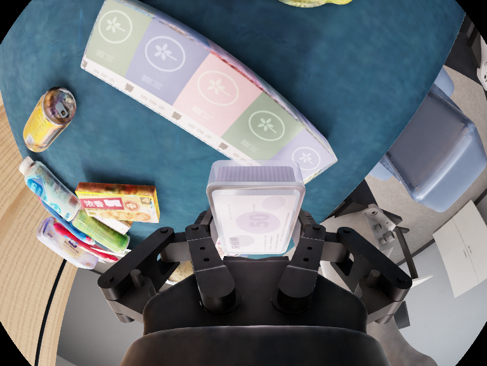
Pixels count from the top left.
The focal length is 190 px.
- By how much should the gripper move forward to bring its tips level with the yellow can near (56,98) in mm?
- 15 mm
- how to center the jaws on the yellow can near (56,98)? left or right, up or down, how much
Answer in mm.
- 247 mm left, then 131 mm up
- how far left-right is the light blue bottle near (68,202) relative to the hand
Answer in mm.
- 387 mm left
- how far ahead of the gripper tips is the light blue bottle near (68,202) along its axis
Answer in mm.
- 108 mm
